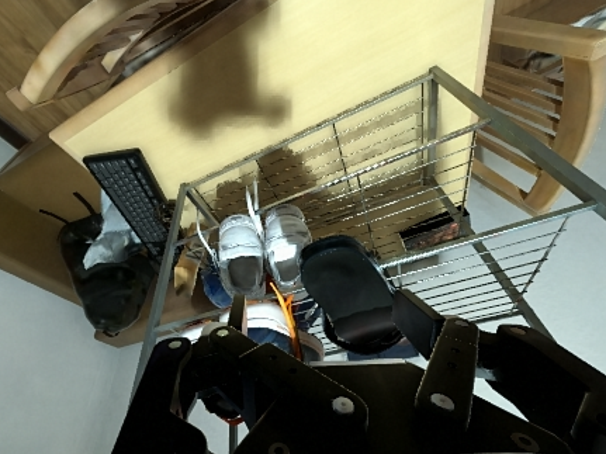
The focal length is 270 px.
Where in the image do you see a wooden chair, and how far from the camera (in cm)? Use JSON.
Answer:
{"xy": [121, 3], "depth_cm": 38.6}

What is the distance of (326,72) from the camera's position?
0.606m

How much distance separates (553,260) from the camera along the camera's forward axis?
3.133 feet

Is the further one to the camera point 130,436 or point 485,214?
point 485,214

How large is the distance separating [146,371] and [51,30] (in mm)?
1521

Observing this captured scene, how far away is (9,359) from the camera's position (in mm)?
781

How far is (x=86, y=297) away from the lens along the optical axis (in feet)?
2.964

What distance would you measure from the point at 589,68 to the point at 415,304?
2.323 feet

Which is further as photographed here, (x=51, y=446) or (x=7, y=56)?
(x=7, y=56)

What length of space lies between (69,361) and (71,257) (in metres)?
0.457

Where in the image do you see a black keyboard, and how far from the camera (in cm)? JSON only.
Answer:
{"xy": [127, 170], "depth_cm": 62.2}

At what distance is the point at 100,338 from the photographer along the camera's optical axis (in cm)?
105.8

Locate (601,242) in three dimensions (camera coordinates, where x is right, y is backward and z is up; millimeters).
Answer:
(869, -956, -77)

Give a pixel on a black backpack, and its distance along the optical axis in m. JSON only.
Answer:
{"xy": [96, 290], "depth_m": 0.928}

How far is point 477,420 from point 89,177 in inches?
49.03

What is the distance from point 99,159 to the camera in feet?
1.964

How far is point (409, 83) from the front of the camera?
633 millimetres

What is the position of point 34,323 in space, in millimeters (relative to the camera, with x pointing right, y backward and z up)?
(-1100, -903, -405)

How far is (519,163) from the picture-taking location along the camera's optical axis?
899mm

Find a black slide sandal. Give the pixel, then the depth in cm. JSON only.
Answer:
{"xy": [347, 269], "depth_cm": 31.7}

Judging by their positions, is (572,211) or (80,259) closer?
(572,211)
